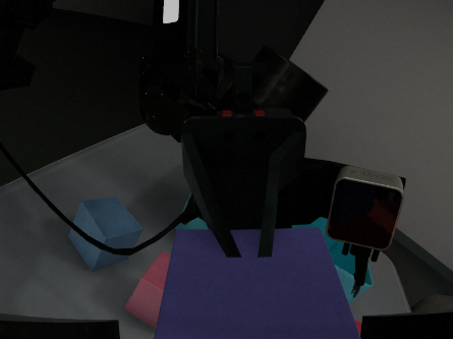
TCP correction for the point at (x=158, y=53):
Left: 6.6 cm and up: 17.5 cm
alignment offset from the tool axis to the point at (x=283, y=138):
Right: 2.2 cm and up: 8.0 cm
